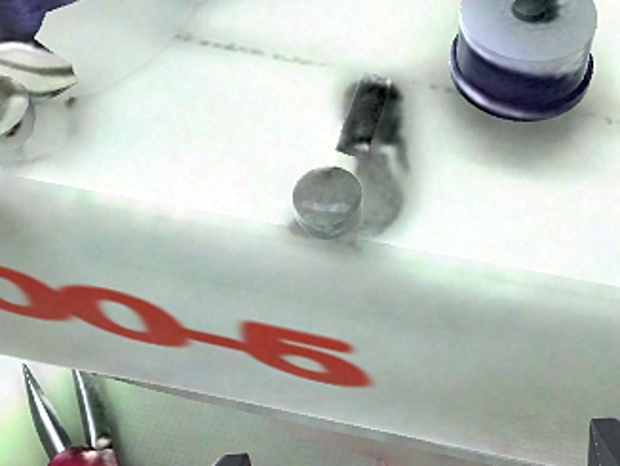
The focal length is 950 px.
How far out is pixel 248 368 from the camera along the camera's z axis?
20.7cm

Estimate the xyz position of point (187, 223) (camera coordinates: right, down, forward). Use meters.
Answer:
(-0.022, -0.002, 0.174)

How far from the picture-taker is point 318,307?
0.18 metres

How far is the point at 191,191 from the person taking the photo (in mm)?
175

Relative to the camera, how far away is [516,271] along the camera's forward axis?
0.16 m

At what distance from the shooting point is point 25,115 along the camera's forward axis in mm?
178

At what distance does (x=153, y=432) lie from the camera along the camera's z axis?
0.41 m

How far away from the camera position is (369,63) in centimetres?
17.6

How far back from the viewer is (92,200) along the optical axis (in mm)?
177

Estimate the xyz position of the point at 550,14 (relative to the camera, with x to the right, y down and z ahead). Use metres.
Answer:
(0.039, -0.036, 0.151)

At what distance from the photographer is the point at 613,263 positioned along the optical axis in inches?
6.27

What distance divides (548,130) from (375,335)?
51mm

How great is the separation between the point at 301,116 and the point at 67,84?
44mm

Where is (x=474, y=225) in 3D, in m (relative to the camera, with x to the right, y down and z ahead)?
(0.029, -0.001, 0.165)
